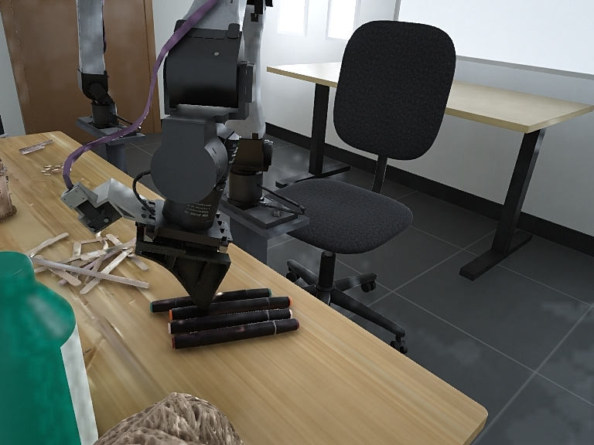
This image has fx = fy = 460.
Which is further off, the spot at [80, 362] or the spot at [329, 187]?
The spot at [329, 187].

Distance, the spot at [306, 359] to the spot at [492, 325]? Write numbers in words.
Five feet.

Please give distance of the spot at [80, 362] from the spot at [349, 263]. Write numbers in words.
Six feet.

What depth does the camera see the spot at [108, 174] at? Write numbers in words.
Three feet.

